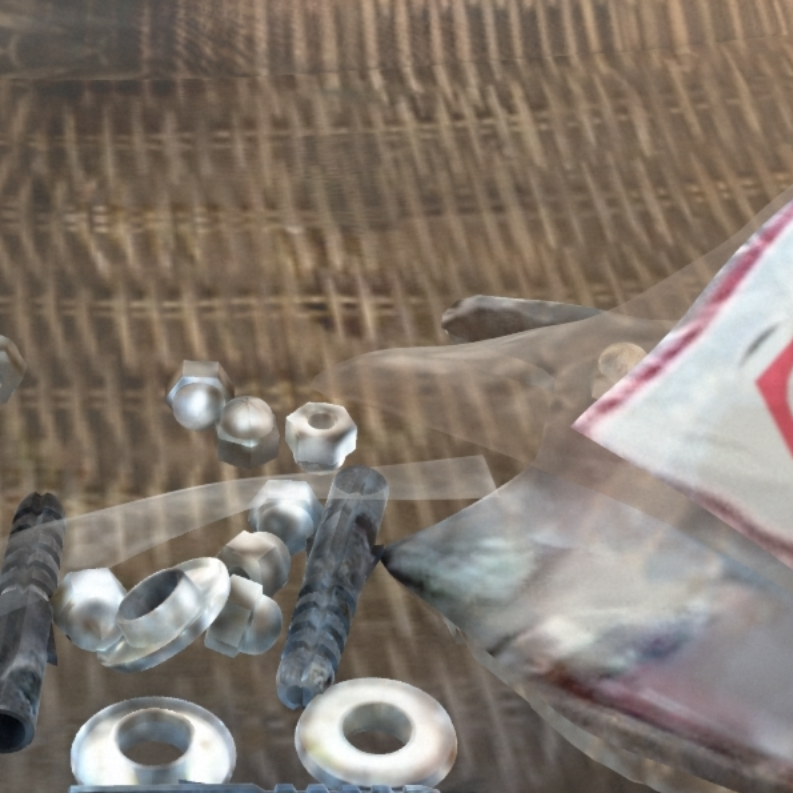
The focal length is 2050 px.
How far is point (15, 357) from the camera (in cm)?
37.3
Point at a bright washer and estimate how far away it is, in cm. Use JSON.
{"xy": [352, 712], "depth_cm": 30.9}
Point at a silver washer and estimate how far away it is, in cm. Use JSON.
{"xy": [141, 615], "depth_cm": 32.3}
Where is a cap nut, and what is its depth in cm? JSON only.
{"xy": [315, 424], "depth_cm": 36.4}
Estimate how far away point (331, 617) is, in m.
0.321
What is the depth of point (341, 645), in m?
0.321
